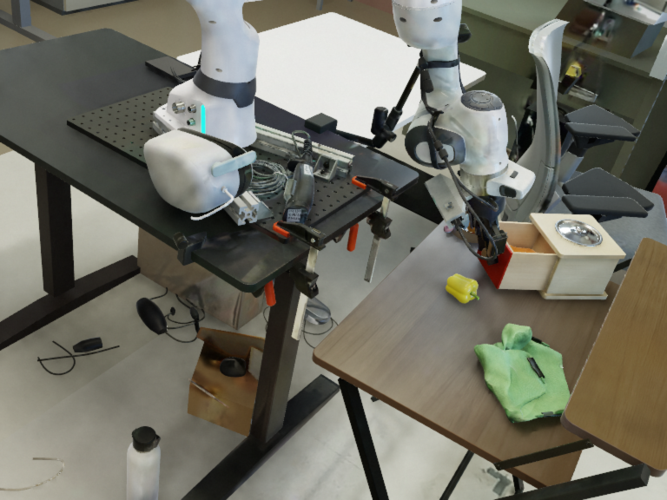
**Question:** Tell me the distance from the viewpoint to the yellow bell pepper at (461, 290).
**Answer:** 1.37 m.

**Question:** Which one's nearer, the green cloth at (511, 363) or the steel pot lid at (577, 229)?
**Answer:** The green cloth.

**Question:** Distance of the green cloth at (511, 363) relative to the steel pot lid at (577, 229)?
**Answer:** 0.37 m.

